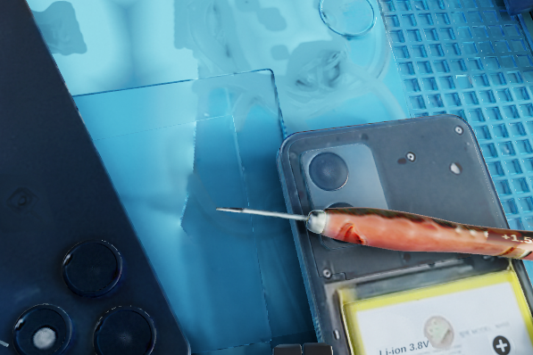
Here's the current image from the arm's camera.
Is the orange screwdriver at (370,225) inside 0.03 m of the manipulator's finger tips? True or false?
False.
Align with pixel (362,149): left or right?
Right, judging by the image.
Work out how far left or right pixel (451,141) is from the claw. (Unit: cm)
About 5.6 cm right.
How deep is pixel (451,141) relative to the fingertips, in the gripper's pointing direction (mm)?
Roughly 59 mm.
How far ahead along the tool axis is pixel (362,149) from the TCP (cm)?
I'd say 4.8 cm.
